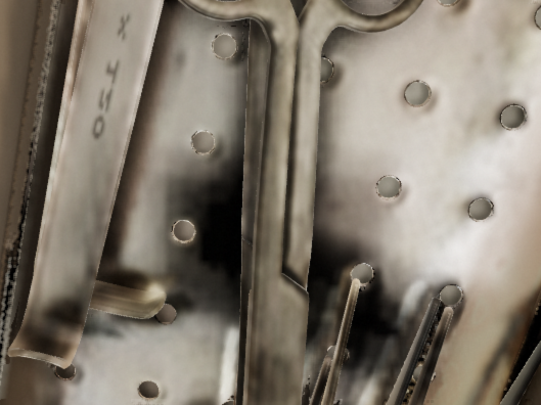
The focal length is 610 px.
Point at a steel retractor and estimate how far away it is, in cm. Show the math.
Pixel: (71, 224)
Opposite edges: (56, 169), (118, 184)
Size in pixels = √((118 - 56)² + (184 - 169)²) = 64 px
Actual size ≈ 1.2 cm
Depth = focal length · actual size / size in pixels = 610 · 1.2 / 64 = 11.4 cm
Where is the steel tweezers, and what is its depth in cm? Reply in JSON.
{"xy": [327, 364], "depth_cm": 13.1}
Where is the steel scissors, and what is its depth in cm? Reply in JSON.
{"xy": [272, 253], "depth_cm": 11.4}
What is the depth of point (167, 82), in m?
0.124
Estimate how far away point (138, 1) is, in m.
0.108
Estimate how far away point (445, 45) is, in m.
0.120
